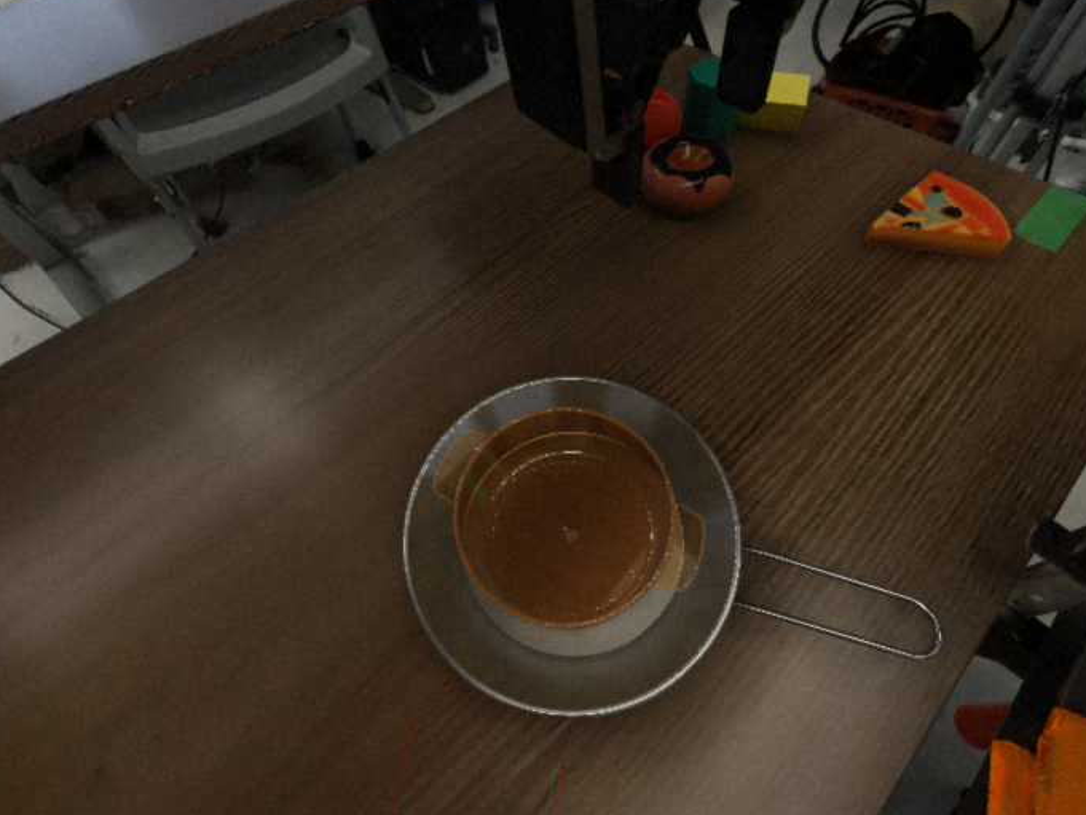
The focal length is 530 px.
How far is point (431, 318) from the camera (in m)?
0.31
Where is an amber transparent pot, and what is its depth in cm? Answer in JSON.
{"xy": [576, 495], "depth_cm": 24.0}
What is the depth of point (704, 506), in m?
0.23
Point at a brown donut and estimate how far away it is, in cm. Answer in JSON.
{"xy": [678, 163], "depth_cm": 34.4}
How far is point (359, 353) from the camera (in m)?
0.30
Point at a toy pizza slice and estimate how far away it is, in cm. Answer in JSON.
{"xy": [952, 227], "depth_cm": 30.0}
